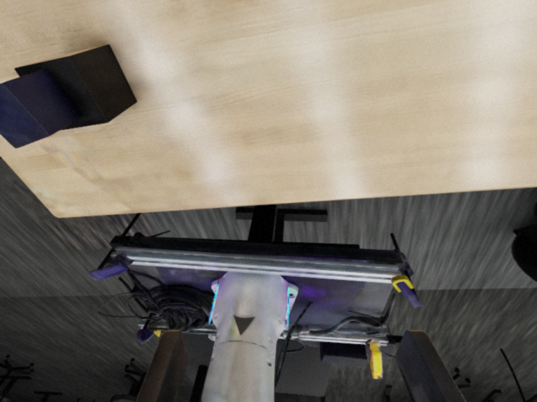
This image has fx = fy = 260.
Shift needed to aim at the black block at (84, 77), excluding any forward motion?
left: 193 mm and up: 76 mm
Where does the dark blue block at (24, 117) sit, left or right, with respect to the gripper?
left
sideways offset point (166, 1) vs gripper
left: 115 mm
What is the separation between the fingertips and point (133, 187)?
399 mm
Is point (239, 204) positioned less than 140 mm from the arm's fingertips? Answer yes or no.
no
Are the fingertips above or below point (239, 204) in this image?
below
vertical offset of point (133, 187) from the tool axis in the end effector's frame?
down: 97 mm
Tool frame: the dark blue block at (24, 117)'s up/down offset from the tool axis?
up: 47 mm
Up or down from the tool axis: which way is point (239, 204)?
down
